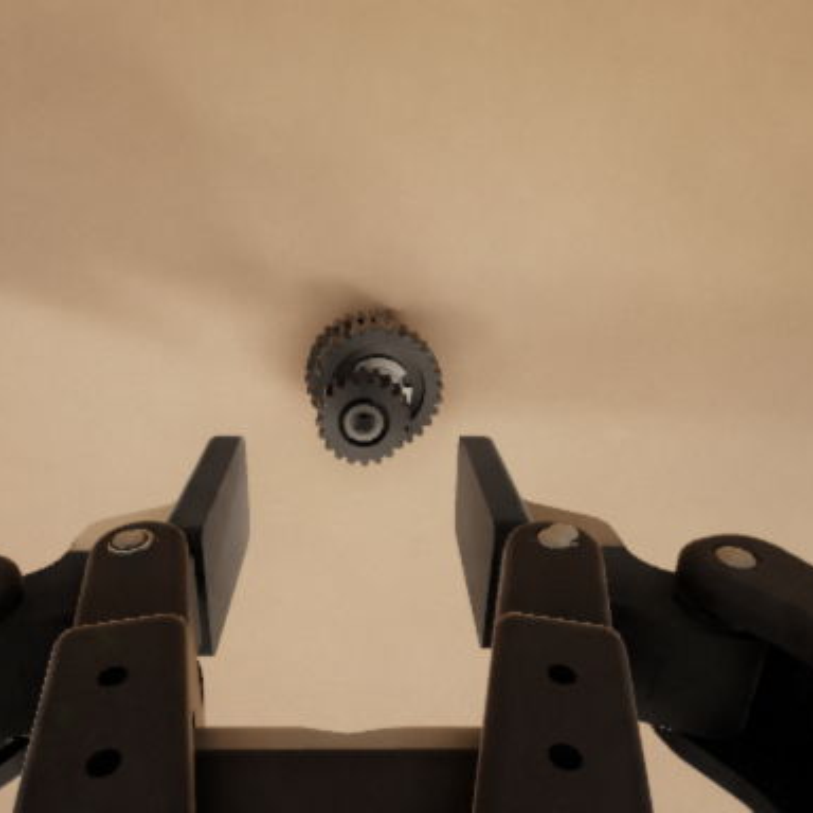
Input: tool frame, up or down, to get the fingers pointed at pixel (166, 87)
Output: up
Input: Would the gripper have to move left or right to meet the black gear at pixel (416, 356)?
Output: right
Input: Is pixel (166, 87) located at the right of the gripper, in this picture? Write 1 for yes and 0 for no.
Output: 0
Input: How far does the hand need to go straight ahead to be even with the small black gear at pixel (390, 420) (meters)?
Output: 0.028
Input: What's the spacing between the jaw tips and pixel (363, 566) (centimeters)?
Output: 8.2
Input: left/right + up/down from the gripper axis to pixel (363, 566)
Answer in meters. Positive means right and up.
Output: 0.002, -0.057
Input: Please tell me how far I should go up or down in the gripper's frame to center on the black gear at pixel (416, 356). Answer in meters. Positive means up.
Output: 0.015
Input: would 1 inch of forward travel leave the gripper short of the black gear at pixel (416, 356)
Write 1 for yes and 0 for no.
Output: 1
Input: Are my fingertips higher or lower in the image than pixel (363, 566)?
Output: higher
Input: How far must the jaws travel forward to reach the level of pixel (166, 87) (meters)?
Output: 0.059
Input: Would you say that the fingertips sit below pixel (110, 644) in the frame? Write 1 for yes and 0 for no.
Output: 0
